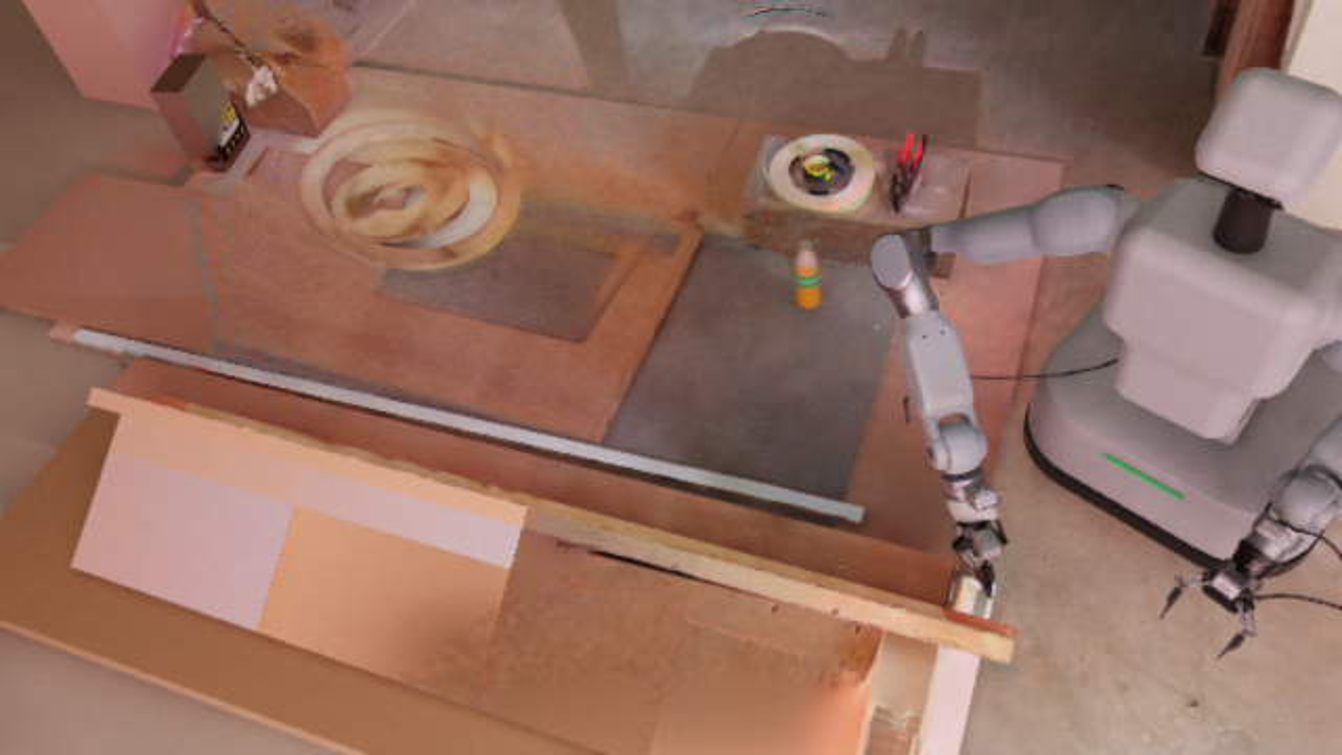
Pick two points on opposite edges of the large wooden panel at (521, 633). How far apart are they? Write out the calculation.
True size ≈ 38.5 cm
Opposite edges: (499, 717), (554, 512)
Size in pixels = √((554 - 499)² + (717 - 512)²) = 212 px
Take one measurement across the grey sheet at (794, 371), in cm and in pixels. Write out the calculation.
True size ≈ 55.0 cm
Opposite edges: (652, 339), (876, 390)
Size in pixels = √((876 - 652)² + (390 - 339)²) = 230 px
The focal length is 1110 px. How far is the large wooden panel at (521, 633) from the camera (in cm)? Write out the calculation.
Distance from the camera = focal length × true size / size in pixels = 1110 × 38.5 / 212 = 201.6 cm
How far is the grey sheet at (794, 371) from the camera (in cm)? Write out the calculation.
Distance from the camera = focal length × true size / size in pixels = 1110 × 55.0 / 230 = 265.4 cm
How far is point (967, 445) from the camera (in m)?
1.934
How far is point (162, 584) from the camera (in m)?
2.302
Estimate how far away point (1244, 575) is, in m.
1.799
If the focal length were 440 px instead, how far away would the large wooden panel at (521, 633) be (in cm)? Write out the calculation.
Distance from the camera = focal length × true size / size in pixels = 440 × 38.5 / 212 = 79.9 cm
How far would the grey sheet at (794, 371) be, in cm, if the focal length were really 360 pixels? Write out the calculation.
Distance from the camera = focal length × true size / size in pixels = 360 × 55.0 / 230 = 86.1 cm
